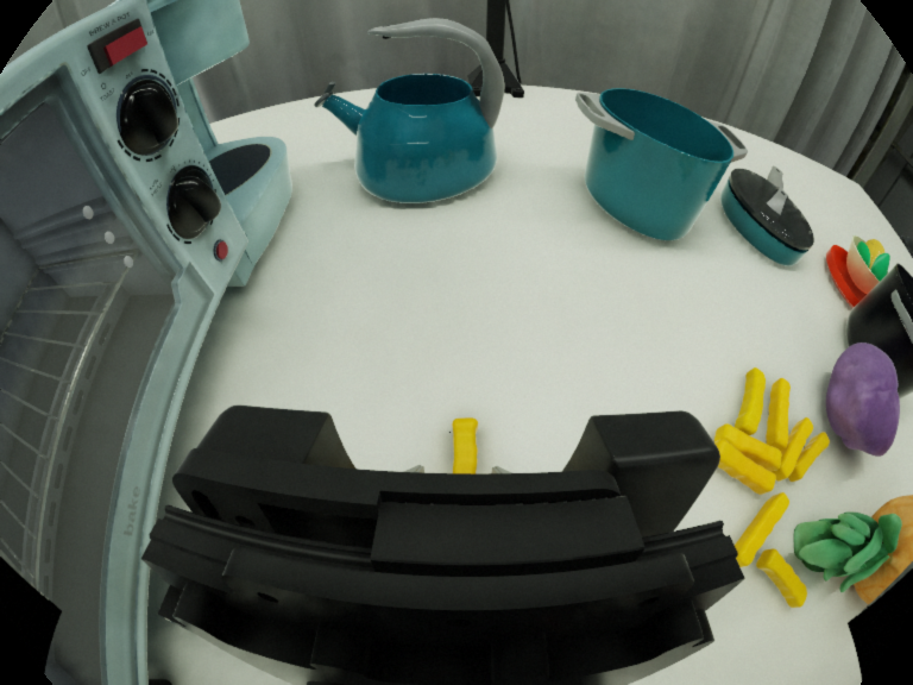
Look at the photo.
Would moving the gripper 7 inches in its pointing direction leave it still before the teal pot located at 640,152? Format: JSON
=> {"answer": false}
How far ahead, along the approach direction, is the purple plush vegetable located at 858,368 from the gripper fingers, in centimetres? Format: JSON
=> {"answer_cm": 1.2}
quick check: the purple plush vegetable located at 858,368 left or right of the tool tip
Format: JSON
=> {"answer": "right"}
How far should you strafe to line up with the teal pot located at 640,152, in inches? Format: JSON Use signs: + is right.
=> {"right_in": 4.7}
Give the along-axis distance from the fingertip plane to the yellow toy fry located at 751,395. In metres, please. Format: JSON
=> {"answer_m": 0.030}
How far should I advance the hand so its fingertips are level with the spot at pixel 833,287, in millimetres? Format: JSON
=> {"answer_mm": 137}
